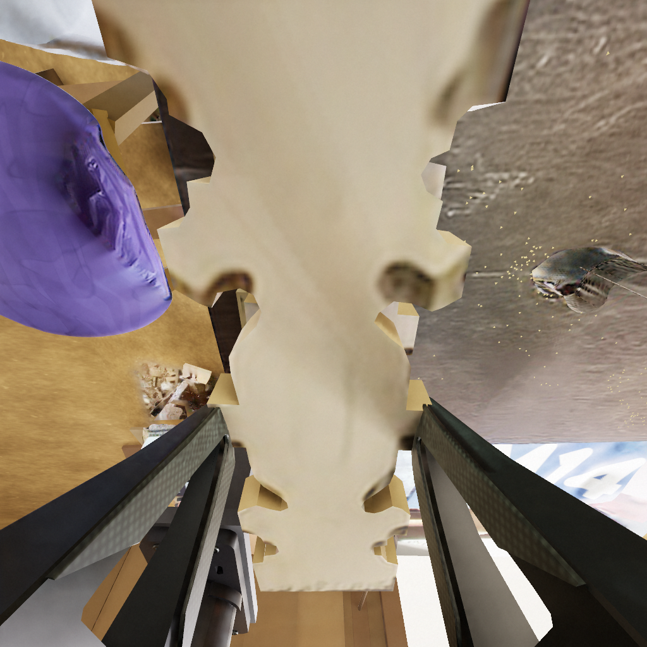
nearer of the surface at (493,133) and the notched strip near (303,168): notched strip near (303,168)
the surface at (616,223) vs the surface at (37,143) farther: surface at (37,143)
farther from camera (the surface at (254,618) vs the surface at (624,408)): surface at (254,618)
